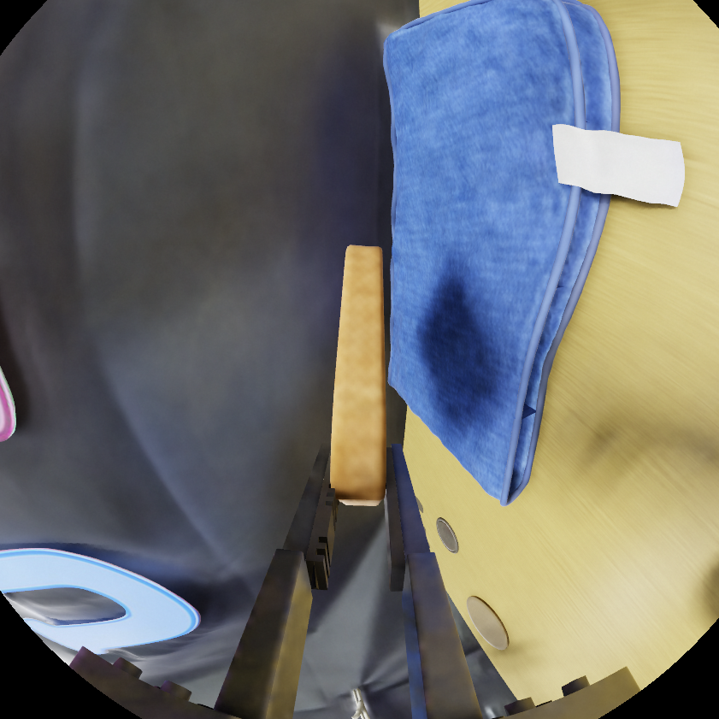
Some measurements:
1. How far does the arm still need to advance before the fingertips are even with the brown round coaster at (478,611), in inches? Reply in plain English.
Projected onto the approach axis, the distance from the fingertips to the brown round coaster at (478,611) comes to 5.0 in.
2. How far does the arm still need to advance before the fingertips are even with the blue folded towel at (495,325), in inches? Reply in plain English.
Projected onto the approach axis, the distance from the fingertips to the blue folded towel at (495,325) comes to 3.2 in.
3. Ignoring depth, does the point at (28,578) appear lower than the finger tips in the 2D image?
Yes.
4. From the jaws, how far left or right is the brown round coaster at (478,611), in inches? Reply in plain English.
The side-to-side move that centers the gripper on the brown round coaster at (478,611) is 5.9 in right.
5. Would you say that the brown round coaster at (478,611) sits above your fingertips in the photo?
No.
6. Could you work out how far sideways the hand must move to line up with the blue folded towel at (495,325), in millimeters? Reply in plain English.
The left/right displacement of the blue folded towel at (495,325) relative to the tool tip is 80 mm right.
